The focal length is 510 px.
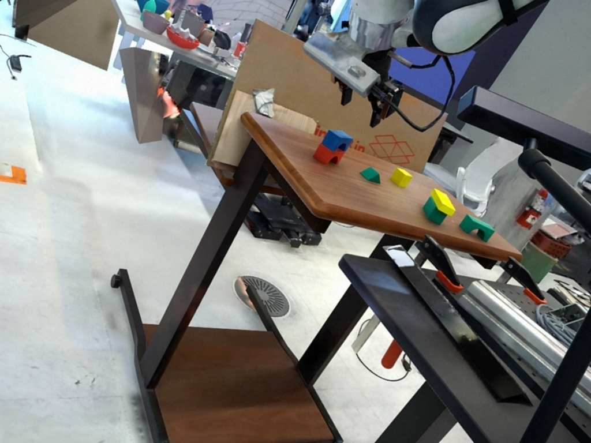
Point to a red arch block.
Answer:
(323,157)

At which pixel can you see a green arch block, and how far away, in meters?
(486, 233), 1.031 meters

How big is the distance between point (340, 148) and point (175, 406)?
0.727 m

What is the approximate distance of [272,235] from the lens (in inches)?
90.88

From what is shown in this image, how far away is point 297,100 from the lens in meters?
1.074

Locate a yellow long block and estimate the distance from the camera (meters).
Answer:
[445,204], 0.942 meters

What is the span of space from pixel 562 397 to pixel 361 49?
0.541 metres

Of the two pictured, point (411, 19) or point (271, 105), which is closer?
point (411, 19)

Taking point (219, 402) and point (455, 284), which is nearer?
point (455, 284)

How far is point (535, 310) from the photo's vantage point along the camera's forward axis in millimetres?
871

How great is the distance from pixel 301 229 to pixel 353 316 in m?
0.998

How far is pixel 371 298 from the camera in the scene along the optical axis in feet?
2.099

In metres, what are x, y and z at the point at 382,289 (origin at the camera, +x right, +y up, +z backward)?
(0.115, -0.090, -0.667)

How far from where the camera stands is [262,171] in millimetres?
980

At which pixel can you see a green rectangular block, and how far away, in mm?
(430,216), 965 mm

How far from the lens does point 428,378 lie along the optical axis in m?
0.555

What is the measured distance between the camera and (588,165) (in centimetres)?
58.6

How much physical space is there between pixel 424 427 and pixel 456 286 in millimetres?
275

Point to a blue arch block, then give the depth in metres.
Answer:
(335, 142), 0.915 metres

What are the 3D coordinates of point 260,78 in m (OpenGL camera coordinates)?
(-0.071, 0.286, -1.011)

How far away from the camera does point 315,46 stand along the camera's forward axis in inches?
30.50

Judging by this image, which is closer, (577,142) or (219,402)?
(577,142)
